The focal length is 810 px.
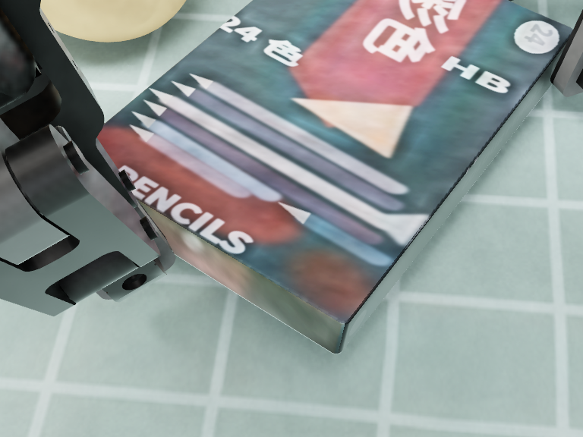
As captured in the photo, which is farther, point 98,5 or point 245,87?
point 98,5

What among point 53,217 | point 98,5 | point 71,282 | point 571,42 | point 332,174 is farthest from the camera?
point 98,5

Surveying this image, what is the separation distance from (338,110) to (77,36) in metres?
0.104

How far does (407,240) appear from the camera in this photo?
21.1cm

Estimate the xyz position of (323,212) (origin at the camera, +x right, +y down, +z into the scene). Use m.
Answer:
(0.008, -0.002, 0.216)

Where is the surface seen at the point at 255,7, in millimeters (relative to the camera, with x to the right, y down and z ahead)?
(-12, -69, 265)

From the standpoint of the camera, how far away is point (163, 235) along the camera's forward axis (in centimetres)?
21.6

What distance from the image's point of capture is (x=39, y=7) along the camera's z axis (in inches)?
5.69

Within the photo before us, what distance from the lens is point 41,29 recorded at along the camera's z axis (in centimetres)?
14.7

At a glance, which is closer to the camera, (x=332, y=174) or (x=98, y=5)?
(x=332, y=174)

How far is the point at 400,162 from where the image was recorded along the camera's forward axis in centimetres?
22.7

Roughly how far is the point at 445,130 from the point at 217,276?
0.256ft

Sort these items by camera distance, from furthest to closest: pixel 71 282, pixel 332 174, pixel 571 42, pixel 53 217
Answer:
pixel 571 42, pixel 332 174, pixel 71 282, pixel 53 217

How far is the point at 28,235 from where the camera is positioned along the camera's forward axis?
0.393ft

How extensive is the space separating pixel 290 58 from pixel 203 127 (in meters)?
0.038

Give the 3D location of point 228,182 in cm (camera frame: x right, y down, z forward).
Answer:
(-1.7, -1.0, 22.2)

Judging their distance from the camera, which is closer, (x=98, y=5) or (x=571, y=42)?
(x=571, y=42)

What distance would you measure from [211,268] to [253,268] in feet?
0.054

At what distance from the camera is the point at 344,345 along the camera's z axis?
8.13 inches

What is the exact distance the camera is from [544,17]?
0.868ft

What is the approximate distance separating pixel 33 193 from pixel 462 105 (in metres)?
0.157

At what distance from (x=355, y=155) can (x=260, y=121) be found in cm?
3.0

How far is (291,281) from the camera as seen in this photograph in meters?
0.204
